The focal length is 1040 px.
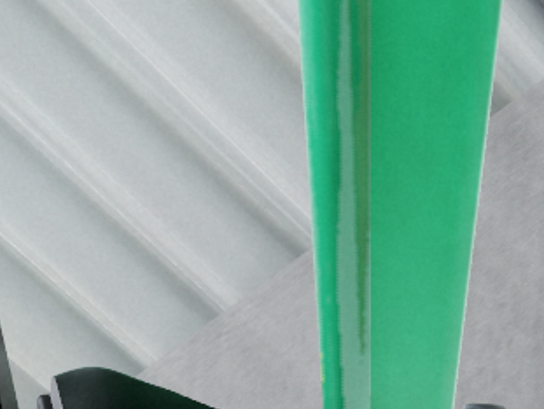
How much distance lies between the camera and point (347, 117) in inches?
4.85

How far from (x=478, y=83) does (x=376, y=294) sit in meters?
0.044

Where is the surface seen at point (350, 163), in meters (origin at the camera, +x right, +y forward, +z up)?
(0.010, 0.129, 0.005)

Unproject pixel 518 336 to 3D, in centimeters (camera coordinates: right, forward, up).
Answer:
(14.4, 59.6, -7.7)

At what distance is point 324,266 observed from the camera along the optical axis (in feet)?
0.481

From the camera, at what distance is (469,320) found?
65.8 centimetres

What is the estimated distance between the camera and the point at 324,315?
0.156 meters

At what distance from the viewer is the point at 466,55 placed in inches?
5.40

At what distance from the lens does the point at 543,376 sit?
545 mm

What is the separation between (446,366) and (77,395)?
0.069 meters

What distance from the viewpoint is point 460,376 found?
613 millimetres

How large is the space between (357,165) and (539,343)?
472mm

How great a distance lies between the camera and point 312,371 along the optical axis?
0.797 meters

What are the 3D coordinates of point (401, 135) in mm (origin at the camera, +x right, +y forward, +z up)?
(18, 144, 10)

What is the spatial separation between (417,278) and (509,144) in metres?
0.686

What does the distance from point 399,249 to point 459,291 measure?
0.80 inches

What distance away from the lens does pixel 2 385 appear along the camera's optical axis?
0.220m
